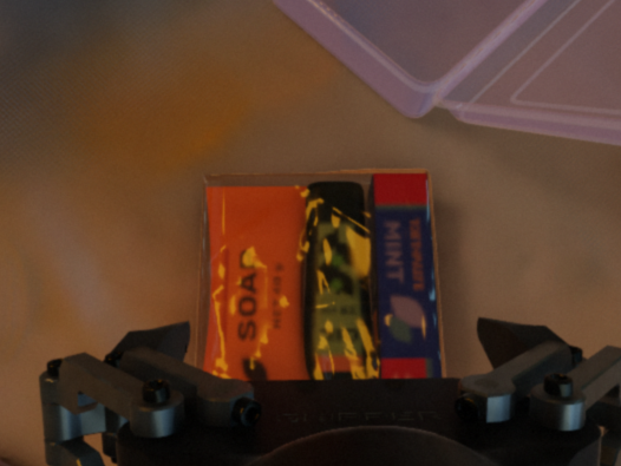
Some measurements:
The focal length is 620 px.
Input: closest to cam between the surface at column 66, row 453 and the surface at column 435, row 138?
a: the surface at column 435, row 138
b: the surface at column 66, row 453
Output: b
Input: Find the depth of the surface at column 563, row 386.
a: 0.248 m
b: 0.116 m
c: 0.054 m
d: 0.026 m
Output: b
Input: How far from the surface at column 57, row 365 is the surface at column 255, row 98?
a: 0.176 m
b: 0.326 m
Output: a
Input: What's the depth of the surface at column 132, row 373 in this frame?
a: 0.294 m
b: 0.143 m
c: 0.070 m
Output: b
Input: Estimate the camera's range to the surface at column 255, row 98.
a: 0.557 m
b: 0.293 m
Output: b
